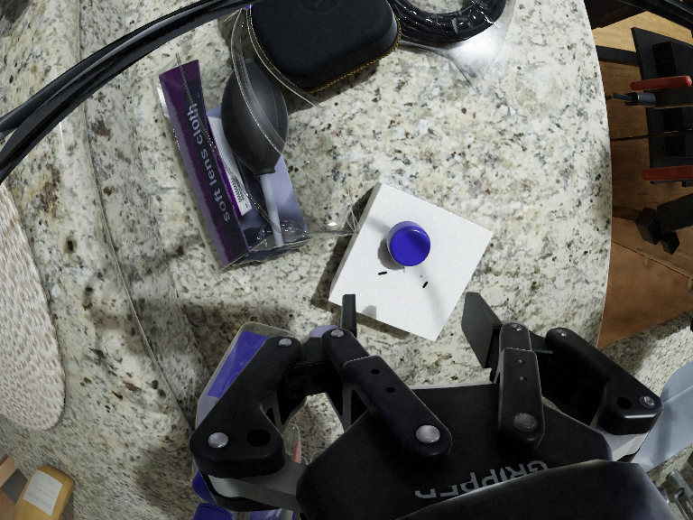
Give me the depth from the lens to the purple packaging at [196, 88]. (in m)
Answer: About 0.194 metres.
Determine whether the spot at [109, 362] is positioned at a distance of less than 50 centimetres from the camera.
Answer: Yes.
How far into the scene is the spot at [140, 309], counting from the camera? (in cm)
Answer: About 25.1 centimetres.
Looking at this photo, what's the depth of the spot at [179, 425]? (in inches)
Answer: About 9.8 inches.
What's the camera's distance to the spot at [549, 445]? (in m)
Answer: About 0.065 metres.
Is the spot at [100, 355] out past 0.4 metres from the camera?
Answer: No.
